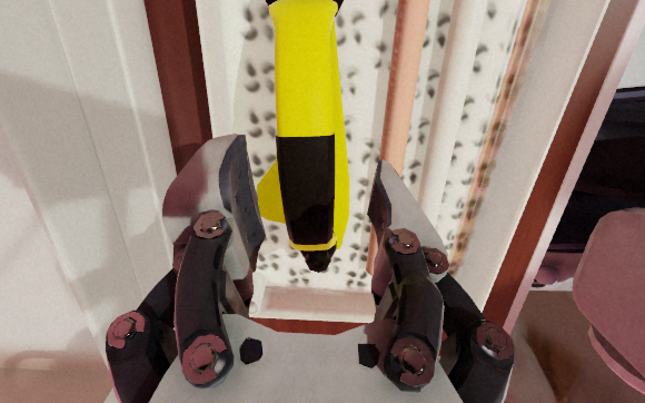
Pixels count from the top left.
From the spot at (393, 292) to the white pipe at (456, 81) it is 13cm.
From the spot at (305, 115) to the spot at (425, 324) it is 8cm.
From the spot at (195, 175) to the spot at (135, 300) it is 11cm.
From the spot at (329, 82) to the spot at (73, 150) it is 10cm.
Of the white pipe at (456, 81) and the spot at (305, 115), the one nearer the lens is the spot at (305, 115).
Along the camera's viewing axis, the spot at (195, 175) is 8cm out.
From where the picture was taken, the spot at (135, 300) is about 15cm away.
